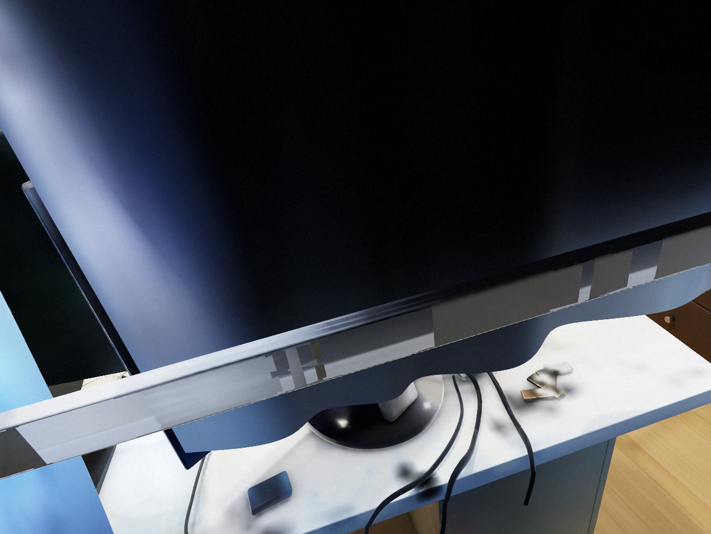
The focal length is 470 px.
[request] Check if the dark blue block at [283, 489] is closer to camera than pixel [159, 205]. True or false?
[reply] false
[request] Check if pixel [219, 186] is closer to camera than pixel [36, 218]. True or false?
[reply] true
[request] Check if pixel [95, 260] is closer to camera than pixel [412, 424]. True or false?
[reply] true
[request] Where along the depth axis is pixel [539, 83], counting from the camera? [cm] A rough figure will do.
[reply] approx. 38 centimeters
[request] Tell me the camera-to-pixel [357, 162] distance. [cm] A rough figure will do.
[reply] approx. 38 centimeters
